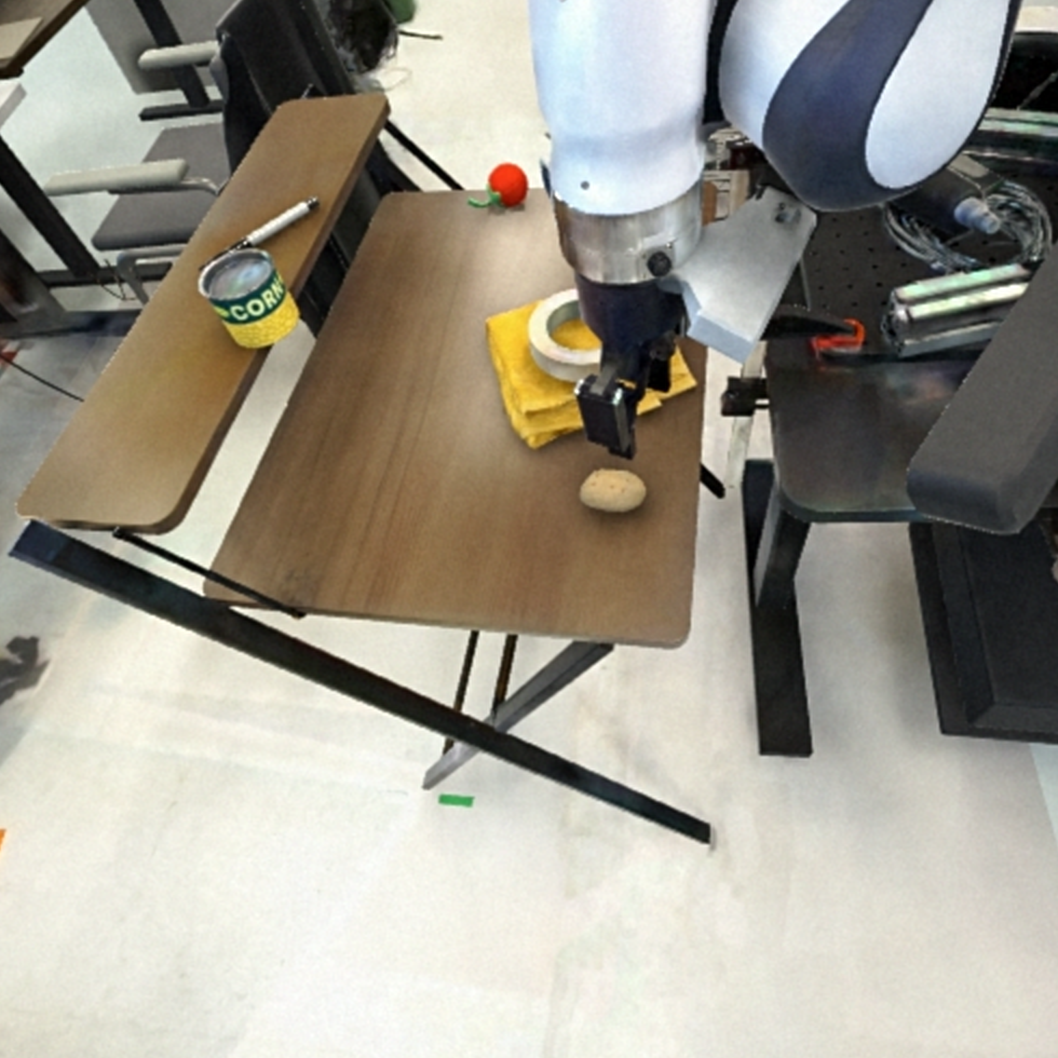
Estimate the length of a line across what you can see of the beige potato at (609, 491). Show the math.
Actual size ≈ 5.6 cm
Opposite edges: (580, 491), (645, 491)
Size in the image = 645 − 580 = 65 px
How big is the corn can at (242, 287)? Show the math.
Actual size ≈ 8.4 cm
Opposite edges: (226, 255), (270, 343)
Size in the image = √((270 − 226)² + (343 − 255)²) = 98 px
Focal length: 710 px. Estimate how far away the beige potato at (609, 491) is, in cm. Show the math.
Depth = focal length × actual size / size in the image = 710 × 5.6 / 65 = 61.2 cm
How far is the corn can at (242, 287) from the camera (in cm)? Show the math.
Depth = focal length × actual size / size in the image = 710 × 8.4 / 98 = 60.9 cm
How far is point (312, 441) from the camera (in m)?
0.749
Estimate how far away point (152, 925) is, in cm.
117.8
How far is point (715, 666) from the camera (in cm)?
128.5
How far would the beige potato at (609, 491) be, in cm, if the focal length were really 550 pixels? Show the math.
Depth = focal length × actual size / size in the image = 550 × 5.6 / 65 = 47.4 cm
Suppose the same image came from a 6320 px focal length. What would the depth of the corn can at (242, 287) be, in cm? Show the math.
Depth = focal length × actual size / size in the image = 6320 × 8.4 / 98 = 541.7 cm
